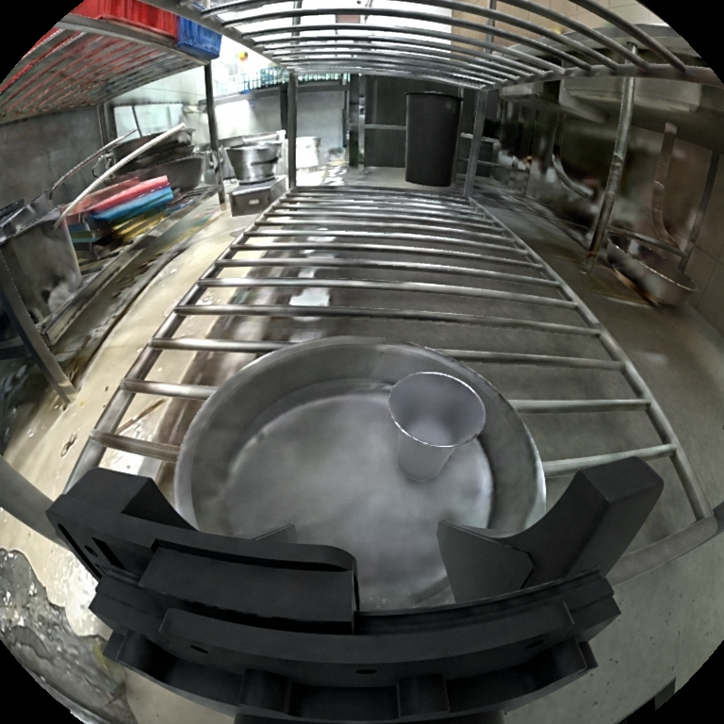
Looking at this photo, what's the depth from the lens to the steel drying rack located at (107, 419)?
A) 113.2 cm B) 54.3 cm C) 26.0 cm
C
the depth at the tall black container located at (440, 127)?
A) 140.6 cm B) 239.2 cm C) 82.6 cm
A
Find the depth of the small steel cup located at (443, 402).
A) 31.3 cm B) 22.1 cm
B
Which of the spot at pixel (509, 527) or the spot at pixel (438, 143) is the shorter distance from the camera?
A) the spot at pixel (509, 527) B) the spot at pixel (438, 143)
A
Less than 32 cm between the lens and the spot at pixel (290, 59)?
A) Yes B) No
B
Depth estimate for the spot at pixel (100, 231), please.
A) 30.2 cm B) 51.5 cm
B
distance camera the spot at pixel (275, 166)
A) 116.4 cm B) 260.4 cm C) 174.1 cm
A
